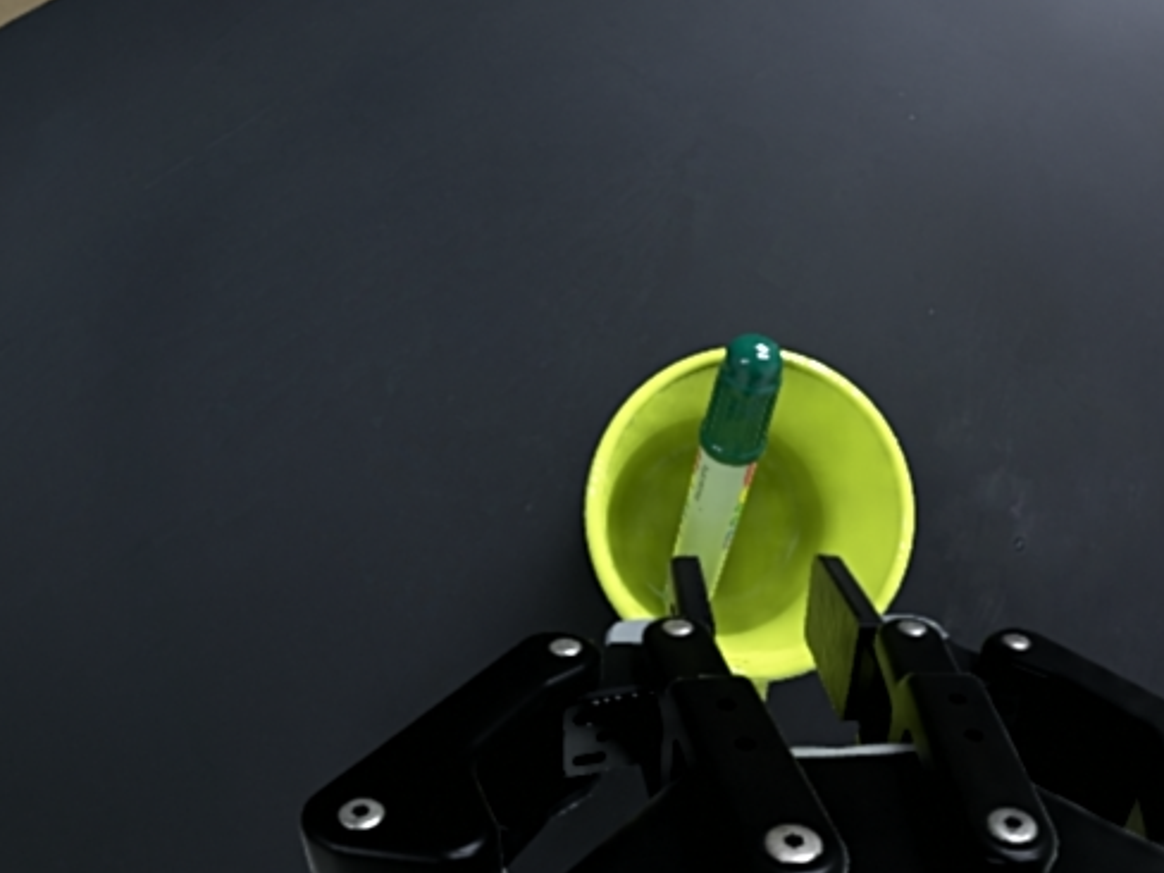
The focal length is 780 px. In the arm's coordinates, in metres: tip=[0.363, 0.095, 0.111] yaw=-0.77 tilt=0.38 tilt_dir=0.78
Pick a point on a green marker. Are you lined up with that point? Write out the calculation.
Green marker: pixel (716, 518)
Where the gripper would land: (709, 583)
Offset right in the image ≈ -0.003 m
Offset up in the image ≈ 0.020 m
Image right, in the arm's axes = (cos(yaw), sin(yaw)) = (cos(-0.77), sin(-0.77)) = (0.718, -0.696)
Image up, in the arm's axes = (-sin(yaw), cos(yaw)) = (0.696, 0.718)
Move = offset right × image right + offset up × image up = -0.003 × (0.718, -0.696) + 0.020 × (0.696, 0.718) = (0.012, 0.016) m
Target = tip + move = (0.363, 0.095) + (0.012, 0.016) = (0.375, 0.111) m
Distance to move = √(0.012² + 0.016²) = 0.02000 m
Lined up (within 0.02 m)? 0.02000 ≥ 0.02, so no
